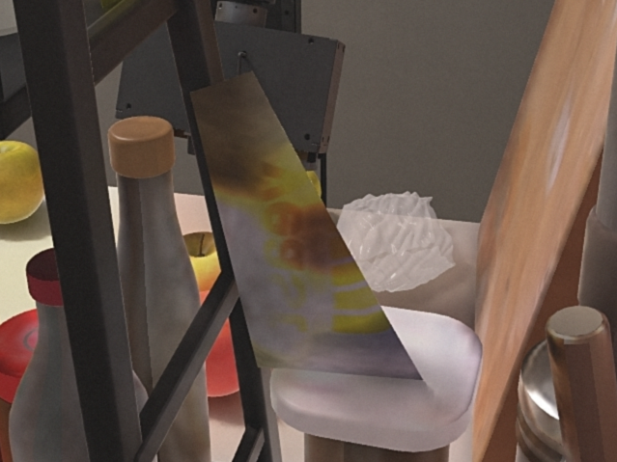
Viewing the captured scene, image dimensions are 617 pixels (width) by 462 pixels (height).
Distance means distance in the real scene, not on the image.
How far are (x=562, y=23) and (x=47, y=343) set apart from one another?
0.484 metres

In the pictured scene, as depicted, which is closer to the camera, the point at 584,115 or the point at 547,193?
the point at 584,115

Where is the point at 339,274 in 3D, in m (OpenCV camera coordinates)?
(0.014, 0.019, 0.478)

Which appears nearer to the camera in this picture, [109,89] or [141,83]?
[141,83]

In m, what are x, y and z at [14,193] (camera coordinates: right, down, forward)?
(-0.261, -0.033, 0.946)

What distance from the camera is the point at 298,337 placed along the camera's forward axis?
0.492 meters

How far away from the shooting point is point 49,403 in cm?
44.2

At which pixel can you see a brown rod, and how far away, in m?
(580, 372), 0.388 m

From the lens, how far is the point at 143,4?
38.8 cm

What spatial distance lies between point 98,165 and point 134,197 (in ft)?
0.516

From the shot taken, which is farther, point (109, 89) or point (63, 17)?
point (109, 89)

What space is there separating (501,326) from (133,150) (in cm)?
31.7

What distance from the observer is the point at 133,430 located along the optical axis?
40.0cm

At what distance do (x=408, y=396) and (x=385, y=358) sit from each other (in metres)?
0.020

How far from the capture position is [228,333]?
72.5cm

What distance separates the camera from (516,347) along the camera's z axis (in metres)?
0.640

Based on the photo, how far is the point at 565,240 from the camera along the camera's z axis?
588 mm

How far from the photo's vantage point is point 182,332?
0.535 meters
